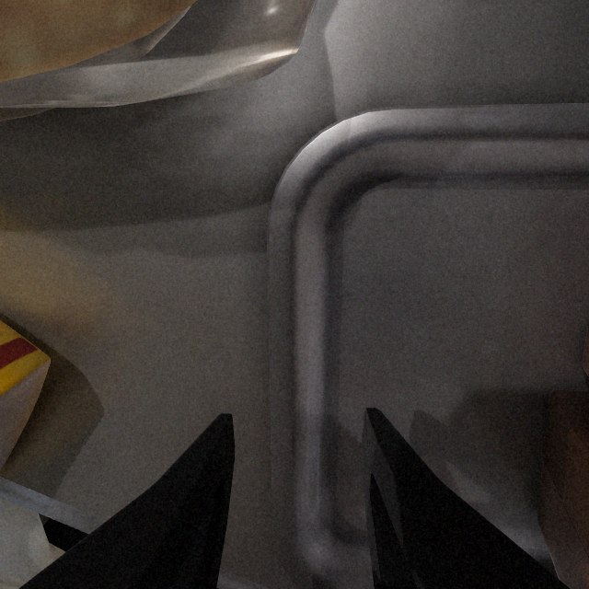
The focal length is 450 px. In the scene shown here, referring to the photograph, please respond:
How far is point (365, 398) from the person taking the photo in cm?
16.9

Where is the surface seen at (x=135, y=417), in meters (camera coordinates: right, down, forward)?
(-0.069, 0.054, 0.195)

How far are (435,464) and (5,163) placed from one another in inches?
7.94

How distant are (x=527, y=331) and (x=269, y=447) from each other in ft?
0.365

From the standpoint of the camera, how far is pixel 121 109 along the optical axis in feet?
0.521

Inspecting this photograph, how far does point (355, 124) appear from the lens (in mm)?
124

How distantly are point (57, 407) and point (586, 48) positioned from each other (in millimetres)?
240

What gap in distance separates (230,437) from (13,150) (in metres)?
0.141

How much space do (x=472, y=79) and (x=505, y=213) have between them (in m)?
0.044

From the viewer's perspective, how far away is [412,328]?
159 millimetres

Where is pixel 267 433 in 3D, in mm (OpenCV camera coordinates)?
(-11, 59, 188)

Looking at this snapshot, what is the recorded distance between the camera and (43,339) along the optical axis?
19.0 centimetres

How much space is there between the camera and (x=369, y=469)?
0.099 m

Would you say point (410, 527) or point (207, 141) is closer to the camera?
point (410, 527)

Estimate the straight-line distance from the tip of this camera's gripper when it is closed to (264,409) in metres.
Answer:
0.076

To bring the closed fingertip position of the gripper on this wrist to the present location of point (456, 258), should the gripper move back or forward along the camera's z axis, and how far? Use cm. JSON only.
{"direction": "forward", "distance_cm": 3.9}

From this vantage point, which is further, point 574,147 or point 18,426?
point 18,426

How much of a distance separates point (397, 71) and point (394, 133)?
0.115 feet

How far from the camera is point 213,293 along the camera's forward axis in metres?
0.174

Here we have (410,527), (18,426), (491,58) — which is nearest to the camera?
(410,527)

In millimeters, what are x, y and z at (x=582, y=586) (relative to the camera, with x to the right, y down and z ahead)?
(84, 85, 130)

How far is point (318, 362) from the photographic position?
0.163 m

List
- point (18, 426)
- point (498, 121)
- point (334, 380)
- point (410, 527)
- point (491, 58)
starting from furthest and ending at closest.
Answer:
point (18, 426), point (334, 380), point (491, 58), point (498, 121), point (410, 527)

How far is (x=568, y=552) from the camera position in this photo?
0.459ft

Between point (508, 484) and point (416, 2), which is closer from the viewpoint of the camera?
point (416, 2)

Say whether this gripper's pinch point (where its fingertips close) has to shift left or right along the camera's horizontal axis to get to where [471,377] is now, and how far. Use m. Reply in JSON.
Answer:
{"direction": "right", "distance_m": 0.063}

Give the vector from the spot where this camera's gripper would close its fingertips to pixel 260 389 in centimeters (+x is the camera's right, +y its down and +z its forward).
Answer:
(-1.5, 0.5, 7.1)
